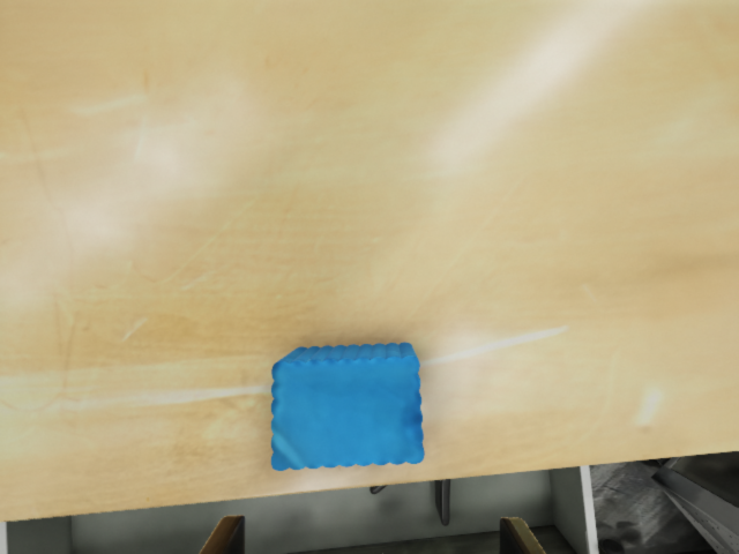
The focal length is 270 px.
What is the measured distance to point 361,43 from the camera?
0.151 meters

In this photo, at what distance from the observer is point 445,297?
14.6 cm

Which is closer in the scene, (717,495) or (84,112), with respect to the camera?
(84,112)

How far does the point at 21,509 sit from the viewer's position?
5.52 inches

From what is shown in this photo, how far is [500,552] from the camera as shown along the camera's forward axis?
90mm

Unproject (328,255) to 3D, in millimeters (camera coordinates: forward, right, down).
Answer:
(146, -22, -11)

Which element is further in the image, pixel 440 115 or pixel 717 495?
pixel 717 495

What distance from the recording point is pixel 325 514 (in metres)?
0.343

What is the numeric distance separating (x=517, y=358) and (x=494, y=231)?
69mm

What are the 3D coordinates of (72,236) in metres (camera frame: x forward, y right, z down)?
(0.145, -0.158, -0.022)

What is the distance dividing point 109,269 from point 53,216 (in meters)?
0.041

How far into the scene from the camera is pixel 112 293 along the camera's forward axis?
14.4 cm

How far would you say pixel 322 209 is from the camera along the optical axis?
147 millimetres

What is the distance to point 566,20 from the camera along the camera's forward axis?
152 millimetres

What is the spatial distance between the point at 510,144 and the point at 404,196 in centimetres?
6.5

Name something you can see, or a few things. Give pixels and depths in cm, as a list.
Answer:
- blue block [329, 416]: 11.4 cm

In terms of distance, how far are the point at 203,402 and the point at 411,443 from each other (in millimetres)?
108
